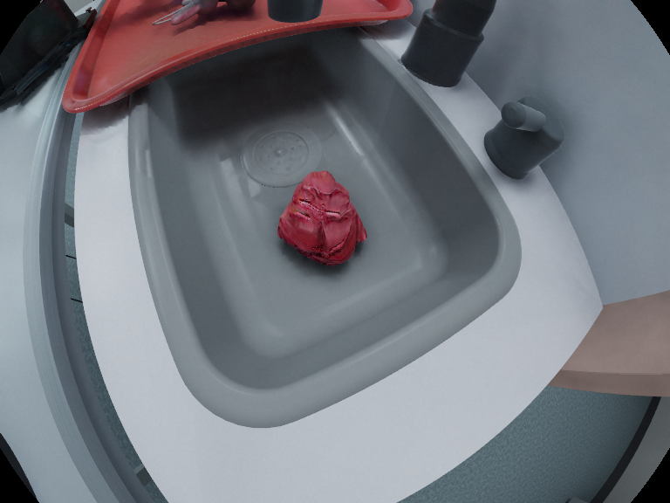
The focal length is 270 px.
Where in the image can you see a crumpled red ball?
(322,229)

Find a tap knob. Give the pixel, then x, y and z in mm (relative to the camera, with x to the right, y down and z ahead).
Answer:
(541, 130), at (105, -62, 98)

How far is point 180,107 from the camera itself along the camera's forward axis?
18.7 cm

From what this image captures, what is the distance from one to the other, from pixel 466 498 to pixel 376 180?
1265 mm

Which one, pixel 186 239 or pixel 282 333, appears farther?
pixel 282 333

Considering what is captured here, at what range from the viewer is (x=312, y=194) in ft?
0.458

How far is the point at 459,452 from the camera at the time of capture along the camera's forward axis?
0.091 m

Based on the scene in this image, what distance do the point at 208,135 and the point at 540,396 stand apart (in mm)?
1392

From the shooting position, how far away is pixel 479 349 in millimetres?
106

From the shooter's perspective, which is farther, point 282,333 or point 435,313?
point 282,333

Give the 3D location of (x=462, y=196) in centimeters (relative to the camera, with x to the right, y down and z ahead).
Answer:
(7.4, -3.2, 14.1)

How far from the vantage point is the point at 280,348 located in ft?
0.485

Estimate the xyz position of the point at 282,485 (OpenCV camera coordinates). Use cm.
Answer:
(-2.2, 9.9, 8.1)

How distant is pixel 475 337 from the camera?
0.107 metres

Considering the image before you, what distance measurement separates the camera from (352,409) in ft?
0.309

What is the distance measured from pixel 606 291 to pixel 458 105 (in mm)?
172

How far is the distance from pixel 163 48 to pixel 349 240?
20.5cm

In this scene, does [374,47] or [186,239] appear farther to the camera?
[374,47]

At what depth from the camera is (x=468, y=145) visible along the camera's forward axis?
0.444 feet
